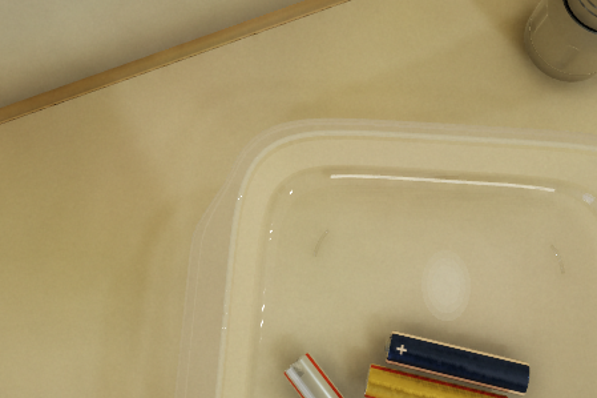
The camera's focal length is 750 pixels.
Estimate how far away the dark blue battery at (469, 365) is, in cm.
22.3
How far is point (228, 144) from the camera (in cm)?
26.4
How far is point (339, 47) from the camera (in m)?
0.271
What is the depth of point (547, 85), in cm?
26.4
